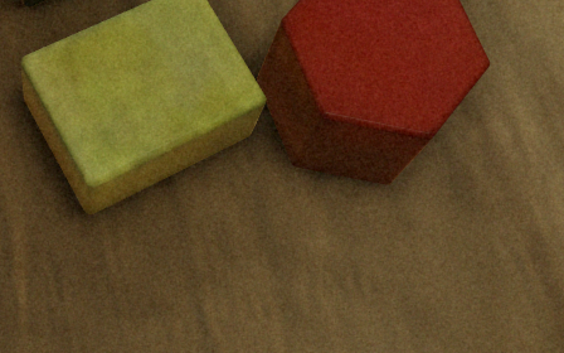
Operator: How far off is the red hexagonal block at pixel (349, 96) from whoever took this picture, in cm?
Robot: 18.8 cm
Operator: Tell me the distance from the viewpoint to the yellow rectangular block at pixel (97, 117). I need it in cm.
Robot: 18.7 cm
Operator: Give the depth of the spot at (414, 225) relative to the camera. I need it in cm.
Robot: 21.4 cm
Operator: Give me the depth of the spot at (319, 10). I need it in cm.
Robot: 19.2 cm
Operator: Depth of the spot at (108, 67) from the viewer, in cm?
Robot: 19.0 cm
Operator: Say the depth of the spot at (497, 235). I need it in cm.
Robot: 21.6 cm
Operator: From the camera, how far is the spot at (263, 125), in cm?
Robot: 21.4 cm
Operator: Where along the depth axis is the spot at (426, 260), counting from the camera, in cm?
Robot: 21.2 cm
